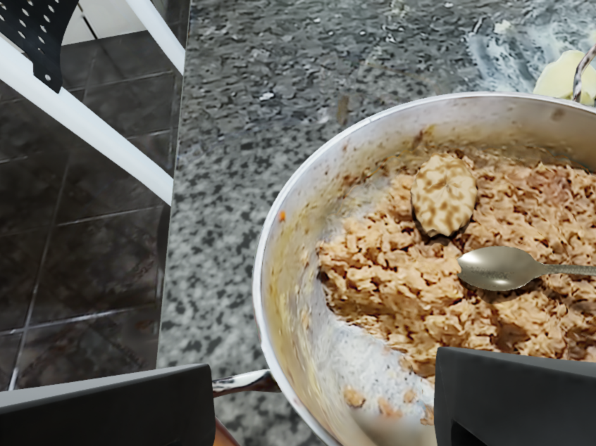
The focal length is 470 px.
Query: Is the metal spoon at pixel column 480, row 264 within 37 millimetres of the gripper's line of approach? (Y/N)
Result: N
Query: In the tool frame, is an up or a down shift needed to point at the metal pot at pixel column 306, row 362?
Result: Down
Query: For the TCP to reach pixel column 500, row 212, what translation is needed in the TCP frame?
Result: Right by 75 millimetres; up by 12 millimetres; forward by 150 millimetres
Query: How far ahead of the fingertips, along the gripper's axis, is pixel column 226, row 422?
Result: 131 millimetres
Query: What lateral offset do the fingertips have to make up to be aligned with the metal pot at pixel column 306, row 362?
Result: Left by 16 millimetres
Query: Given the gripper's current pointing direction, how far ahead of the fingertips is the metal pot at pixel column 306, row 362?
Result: 107 millimetres
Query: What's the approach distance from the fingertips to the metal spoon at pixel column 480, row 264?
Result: 130 millimetres
